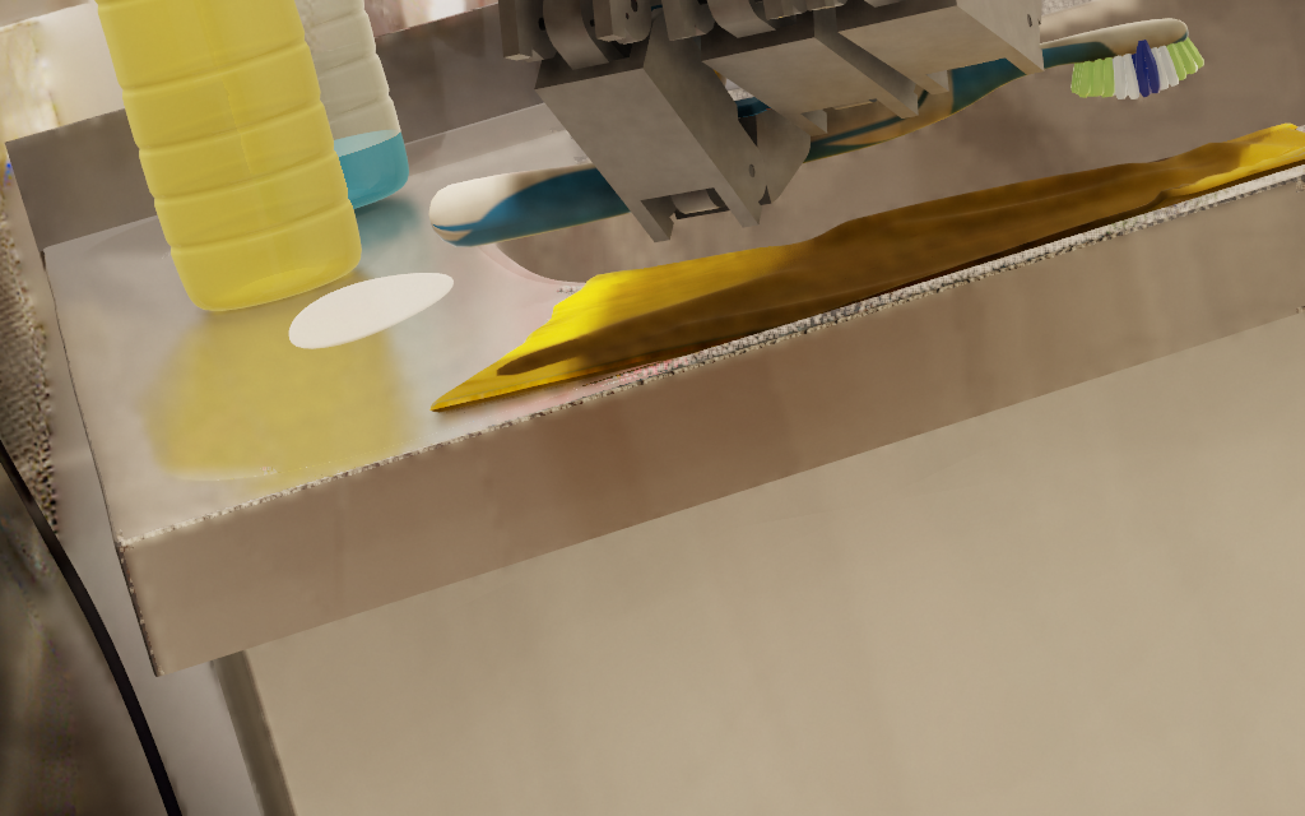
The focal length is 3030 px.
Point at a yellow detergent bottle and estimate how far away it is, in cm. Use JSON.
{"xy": [286, 182], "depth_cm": 92.2}
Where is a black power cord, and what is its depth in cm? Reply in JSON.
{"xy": [61, 564], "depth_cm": 115.7}
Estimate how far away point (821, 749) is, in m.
0.713
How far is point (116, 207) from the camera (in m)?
1.145
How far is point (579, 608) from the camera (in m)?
0.693
